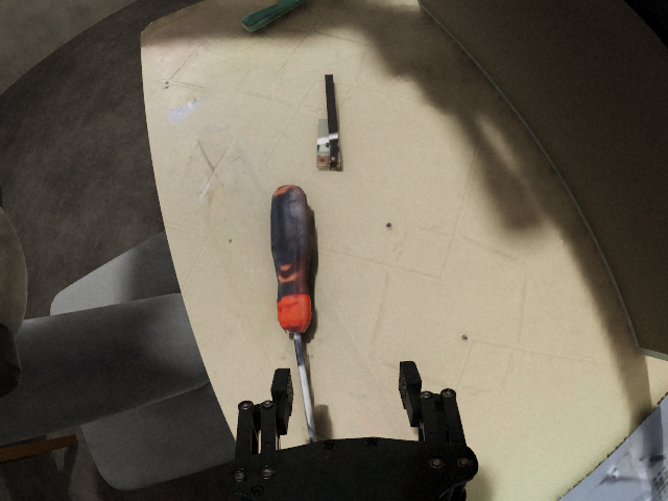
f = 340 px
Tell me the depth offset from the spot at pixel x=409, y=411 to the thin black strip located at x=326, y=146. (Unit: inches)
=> 5.1 in
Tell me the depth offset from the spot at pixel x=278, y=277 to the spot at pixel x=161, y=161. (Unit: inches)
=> 2.0 in
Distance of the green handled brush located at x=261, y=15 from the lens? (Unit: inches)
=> 12.5 in
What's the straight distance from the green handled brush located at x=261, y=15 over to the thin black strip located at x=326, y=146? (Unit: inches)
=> 8.0 in
